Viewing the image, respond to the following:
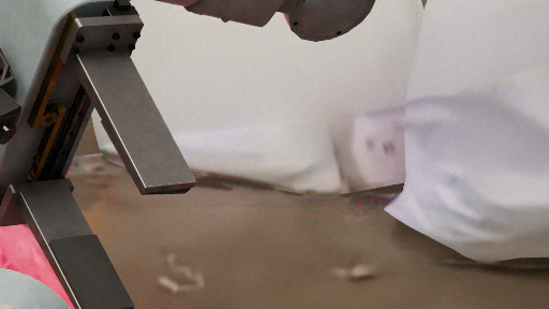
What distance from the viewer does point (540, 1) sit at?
2.900 metres

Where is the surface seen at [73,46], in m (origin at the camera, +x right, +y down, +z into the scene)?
(-0.101, -0.054, 1.030)

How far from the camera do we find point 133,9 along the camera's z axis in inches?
41.18

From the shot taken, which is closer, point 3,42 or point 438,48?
point 3,42

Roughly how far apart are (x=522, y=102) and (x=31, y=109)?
73.69 inches

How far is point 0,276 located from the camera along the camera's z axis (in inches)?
28.62

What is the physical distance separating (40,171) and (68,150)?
0.019 metres

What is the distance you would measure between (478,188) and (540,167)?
97 millimetres

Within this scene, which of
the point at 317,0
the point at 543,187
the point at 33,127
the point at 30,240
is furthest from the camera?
the point at 543,187

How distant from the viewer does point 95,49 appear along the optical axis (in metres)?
1.040

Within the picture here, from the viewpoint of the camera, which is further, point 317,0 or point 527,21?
point 527,21

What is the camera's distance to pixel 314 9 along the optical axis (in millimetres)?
1420

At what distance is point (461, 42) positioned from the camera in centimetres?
293.9

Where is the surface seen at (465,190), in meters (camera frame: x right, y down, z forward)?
(0.271, 0.051, 2.906)

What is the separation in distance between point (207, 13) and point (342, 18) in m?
0.118

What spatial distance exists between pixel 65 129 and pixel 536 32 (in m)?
1.874

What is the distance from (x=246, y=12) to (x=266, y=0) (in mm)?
16

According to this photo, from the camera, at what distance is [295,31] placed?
1.437m

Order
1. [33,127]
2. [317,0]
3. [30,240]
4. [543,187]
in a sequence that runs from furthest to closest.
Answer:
[543,187], [30,240], [317,0], [33,127]

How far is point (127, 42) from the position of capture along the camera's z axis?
1.047m

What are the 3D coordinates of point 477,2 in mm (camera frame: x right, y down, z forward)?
(291, -217, 2942)

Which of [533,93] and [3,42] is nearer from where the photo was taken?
[3,42]

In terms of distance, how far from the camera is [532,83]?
2.887 meters
